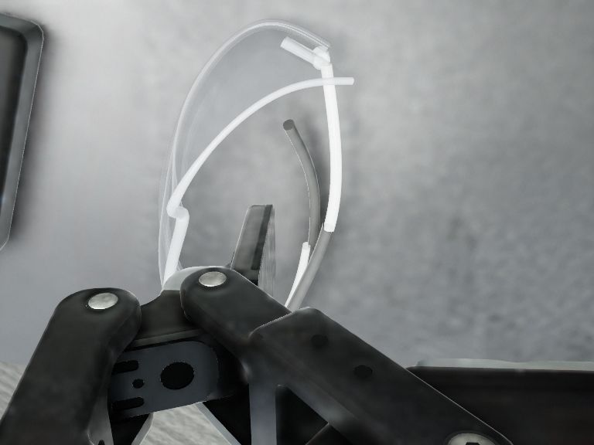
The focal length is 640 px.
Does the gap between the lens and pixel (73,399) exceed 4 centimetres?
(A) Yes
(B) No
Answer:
(A)
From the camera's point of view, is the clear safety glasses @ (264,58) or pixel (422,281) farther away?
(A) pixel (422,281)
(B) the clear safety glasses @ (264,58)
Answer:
(A)
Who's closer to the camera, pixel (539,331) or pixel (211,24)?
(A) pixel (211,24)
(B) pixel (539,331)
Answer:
(A)
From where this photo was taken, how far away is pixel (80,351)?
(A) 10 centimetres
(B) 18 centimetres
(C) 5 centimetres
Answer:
(A)
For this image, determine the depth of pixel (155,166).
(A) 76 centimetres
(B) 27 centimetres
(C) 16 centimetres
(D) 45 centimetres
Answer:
(B)
